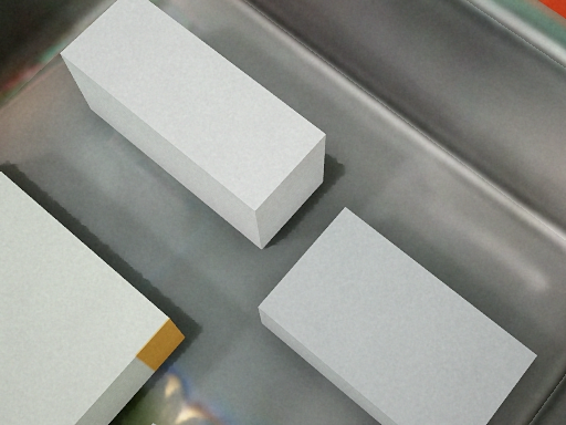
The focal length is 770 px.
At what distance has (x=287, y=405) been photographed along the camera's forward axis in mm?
270

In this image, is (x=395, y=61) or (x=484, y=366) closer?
(x=484, y=366)

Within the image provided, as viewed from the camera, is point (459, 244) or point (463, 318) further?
point (459, 244)

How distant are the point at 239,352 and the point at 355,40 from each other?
0.132m

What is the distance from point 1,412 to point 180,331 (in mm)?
67

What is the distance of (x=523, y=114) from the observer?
27.3 cm

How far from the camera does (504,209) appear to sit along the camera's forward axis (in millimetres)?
292

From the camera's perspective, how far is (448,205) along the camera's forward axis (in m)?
0.294

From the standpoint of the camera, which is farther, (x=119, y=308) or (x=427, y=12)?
(x=427, y=12)

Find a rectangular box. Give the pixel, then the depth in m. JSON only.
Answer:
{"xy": [140, 61], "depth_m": 0.270}

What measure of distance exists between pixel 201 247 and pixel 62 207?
0.057 metres

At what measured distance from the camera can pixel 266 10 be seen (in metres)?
0.325

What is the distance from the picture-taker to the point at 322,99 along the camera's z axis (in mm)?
311

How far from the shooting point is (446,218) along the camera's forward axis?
0.957 feet

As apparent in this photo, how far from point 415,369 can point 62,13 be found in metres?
0.203

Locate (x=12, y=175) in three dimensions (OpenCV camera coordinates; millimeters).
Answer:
(-106, -15, 303)

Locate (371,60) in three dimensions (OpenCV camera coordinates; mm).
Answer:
(36, -61, 309)

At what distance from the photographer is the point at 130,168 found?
0.302 m
